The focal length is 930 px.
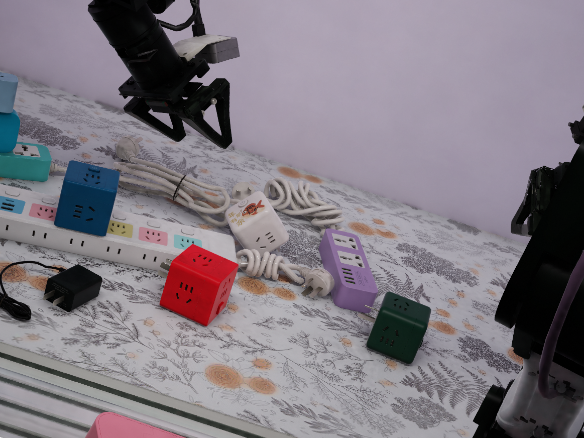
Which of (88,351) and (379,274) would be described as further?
(379,274)

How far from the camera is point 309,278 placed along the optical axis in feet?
3.779

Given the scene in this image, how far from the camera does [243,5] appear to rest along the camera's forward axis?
1.436 m

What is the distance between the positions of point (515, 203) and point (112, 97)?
0.677 metres

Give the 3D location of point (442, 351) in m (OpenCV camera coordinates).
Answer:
(0.182, 0.161, 1.128)

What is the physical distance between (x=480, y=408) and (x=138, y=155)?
2.469 ft

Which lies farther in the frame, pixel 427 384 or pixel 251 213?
pixel 251 213

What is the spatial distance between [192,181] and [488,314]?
1.445ft

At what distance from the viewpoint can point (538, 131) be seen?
4.805ft

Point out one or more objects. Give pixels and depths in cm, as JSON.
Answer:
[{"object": "black power adapter", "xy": [67, 282], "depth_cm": 96.3}, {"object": "white cube plug adapter", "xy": [252, 227], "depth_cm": 115.9}, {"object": "red plug adapter", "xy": [209, 285], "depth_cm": 99.4}, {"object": "dark green plug adapter", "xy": [389, 328], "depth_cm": 105.8}]

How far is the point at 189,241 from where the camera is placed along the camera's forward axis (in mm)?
1116

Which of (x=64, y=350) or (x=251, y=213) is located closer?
(x=64, y=350)

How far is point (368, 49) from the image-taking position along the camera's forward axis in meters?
1.442

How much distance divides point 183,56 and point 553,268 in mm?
620

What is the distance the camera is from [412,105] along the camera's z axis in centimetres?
146.9

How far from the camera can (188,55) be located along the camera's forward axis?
1.044 m

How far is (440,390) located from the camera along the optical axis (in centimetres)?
104.8

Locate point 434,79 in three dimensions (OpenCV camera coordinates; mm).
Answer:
(221, -217, 1450)
